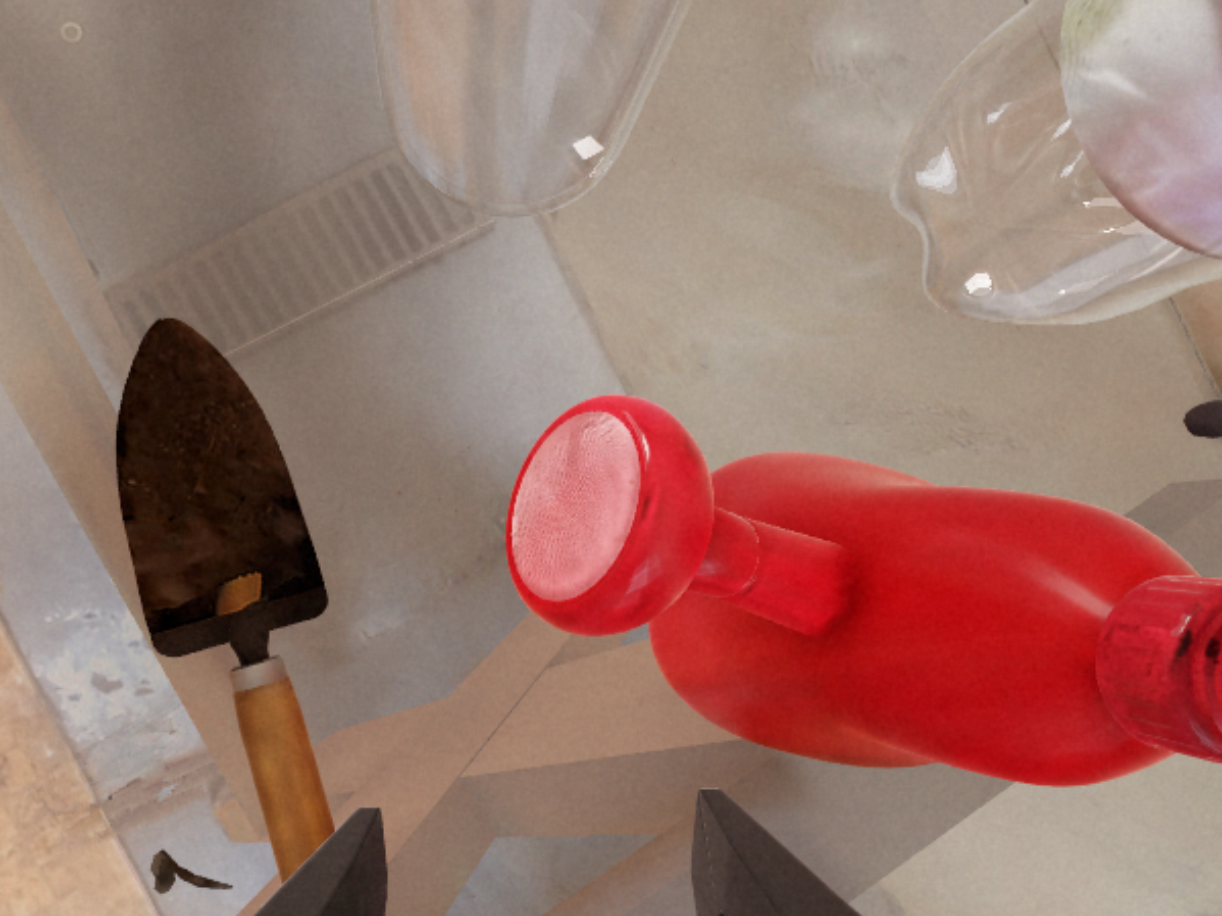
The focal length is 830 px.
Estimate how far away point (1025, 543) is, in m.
0.170
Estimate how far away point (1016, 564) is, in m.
0.169
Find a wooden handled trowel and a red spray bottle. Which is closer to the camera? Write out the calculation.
Wooden handled trowel: at (207, 533), depth ≈ 28.5 cm
Red spray bottle: at (972, 651), depth ≈ 17.0 cm
Compare the depths: 17.0 < 28.5
Closer: red spray bottle
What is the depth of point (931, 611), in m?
0.178
